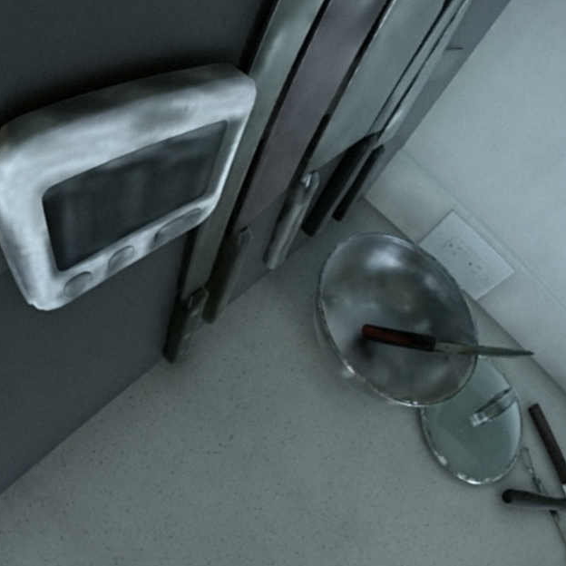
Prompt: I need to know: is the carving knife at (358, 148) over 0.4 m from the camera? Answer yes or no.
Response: No.

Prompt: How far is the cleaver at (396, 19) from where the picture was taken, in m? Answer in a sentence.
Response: It's about 0.14 m away.

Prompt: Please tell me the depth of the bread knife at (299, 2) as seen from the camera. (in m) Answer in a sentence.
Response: It's roughly 0.09 m from the lens.

